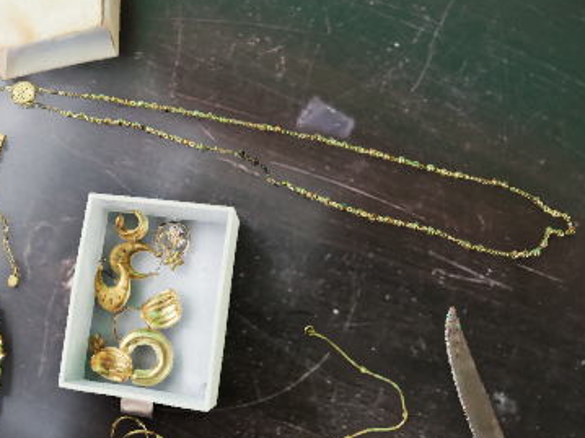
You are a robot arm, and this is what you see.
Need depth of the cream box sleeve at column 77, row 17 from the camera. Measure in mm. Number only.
233

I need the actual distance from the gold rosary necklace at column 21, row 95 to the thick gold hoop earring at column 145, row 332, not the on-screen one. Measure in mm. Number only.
146

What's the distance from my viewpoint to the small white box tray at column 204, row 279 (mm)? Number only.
235

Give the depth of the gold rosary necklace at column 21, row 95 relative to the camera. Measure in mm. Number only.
253

